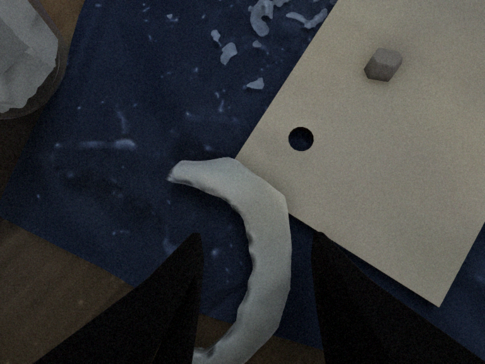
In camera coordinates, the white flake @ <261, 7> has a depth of 149 mm.
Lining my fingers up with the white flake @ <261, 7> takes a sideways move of 1 mm to the right.
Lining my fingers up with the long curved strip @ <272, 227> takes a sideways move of 6 mm to the right.
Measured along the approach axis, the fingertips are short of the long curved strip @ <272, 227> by 8 mm.
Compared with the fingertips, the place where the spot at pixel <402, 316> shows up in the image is lower.
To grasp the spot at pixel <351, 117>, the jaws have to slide right.
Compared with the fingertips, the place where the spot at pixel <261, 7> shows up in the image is higher.
